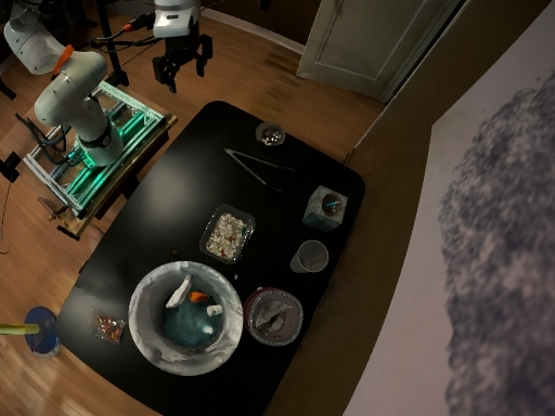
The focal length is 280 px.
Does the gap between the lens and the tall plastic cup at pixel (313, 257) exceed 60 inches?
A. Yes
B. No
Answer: B
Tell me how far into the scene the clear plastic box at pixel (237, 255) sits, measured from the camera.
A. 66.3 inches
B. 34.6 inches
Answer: B
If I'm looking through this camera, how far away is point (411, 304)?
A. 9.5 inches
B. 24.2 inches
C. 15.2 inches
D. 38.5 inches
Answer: C
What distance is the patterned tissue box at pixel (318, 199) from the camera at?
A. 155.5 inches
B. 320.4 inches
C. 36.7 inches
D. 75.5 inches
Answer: C
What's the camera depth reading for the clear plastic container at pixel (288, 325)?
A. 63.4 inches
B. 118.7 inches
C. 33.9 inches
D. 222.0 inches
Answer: C
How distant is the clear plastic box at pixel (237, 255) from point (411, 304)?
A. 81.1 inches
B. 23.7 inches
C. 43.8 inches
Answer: B
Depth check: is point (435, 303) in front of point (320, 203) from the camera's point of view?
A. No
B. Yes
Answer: B
